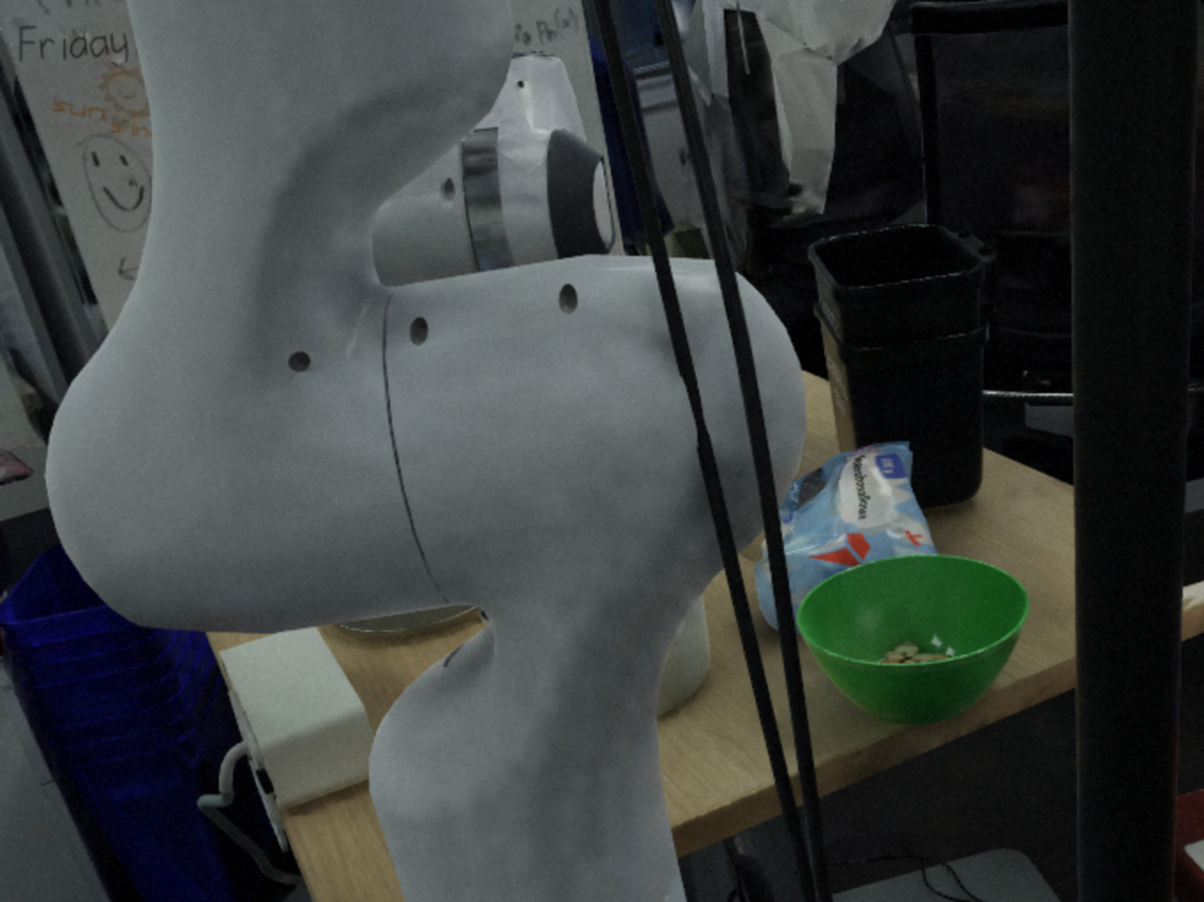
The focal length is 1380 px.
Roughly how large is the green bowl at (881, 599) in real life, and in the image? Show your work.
Real size: about 13.9 cm
Edges: (805, 639), (1018, 639)
Apparent size = 1018 - 805 = 213 px
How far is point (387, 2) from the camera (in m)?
0.38
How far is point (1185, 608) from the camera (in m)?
1.02
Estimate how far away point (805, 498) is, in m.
1.16
